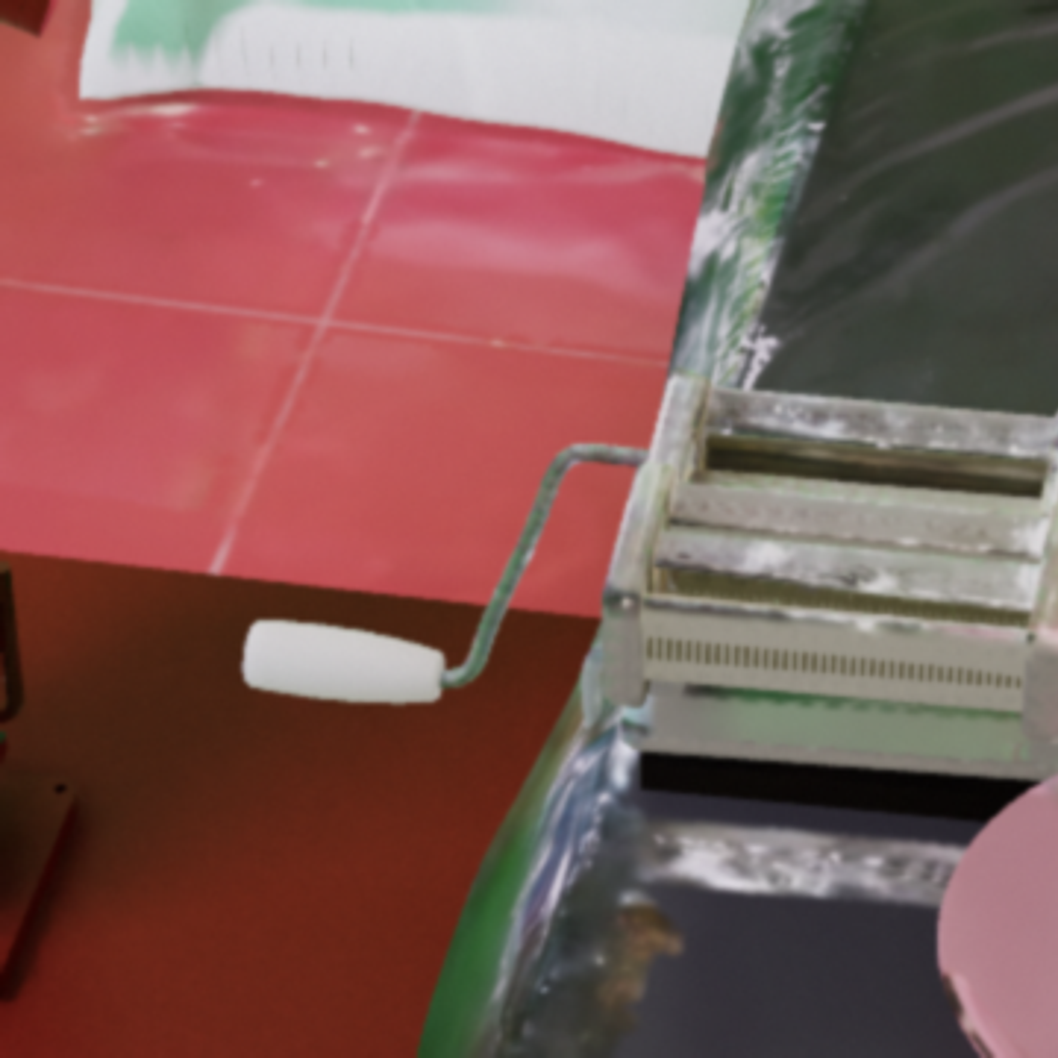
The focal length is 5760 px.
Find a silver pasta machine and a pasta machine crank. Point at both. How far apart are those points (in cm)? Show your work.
Silver pasta machine: pixel (962, 630), depth: about 210.3 cm
Pasta machine crank: pixel (268, 665), depth: about 229.0 cm
Difference across the image: about 27.6 cm
Depth difference = 229.0 - 210.3 = 18.7 cm
Total distance = sqrt(difference across the image^2 + depth difference^2) = sqrt(27.6^2 + 18.7^2) = 33.3 cm
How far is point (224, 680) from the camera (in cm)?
317.5
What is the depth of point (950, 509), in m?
2.17
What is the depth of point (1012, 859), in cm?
216.9
